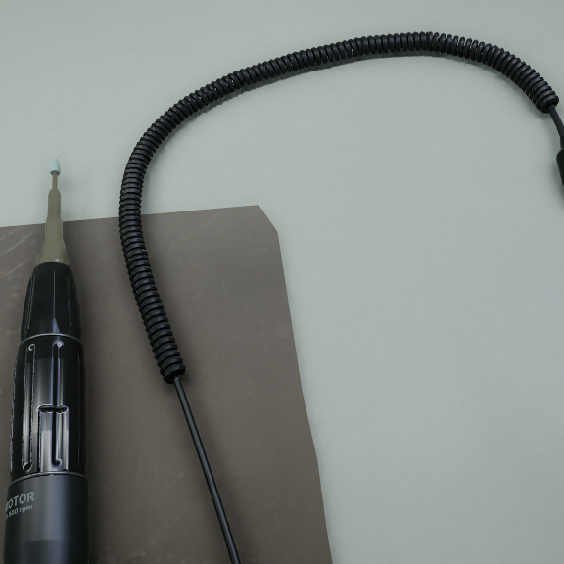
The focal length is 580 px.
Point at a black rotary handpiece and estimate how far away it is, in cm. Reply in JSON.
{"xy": [50, 385], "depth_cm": 21.1}
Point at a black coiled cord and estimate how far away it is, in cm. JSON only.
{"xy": [168, 121], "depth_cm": 30.6}
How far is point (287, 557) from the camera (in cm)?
19.3
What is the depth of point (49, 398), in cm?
20.9
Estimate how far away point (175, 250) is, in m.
0.268
